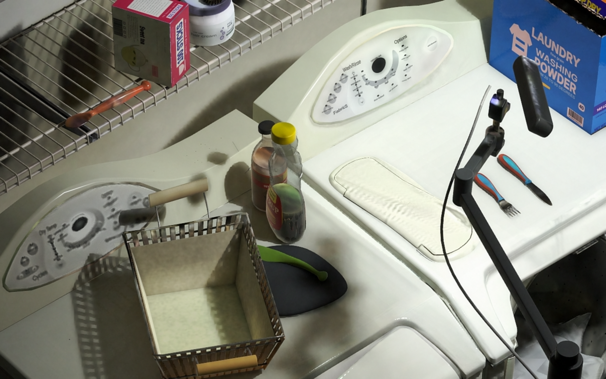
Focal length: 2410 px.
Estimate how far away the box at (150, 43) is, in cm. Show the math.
Physical size ≈ 13.2 cm
Opposite edges: (113, 44), (189, 42)
Size in the image = √((189 - 113)² + (44 - 42)²) = 76 px
Distance = focal length · physical size / size in the image = 2410 · 13.2 / 76 = 418.6 cm
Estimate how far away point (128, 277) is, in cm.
429.3
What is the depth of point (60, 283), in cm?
424.7
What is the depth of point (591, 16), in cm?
467.6
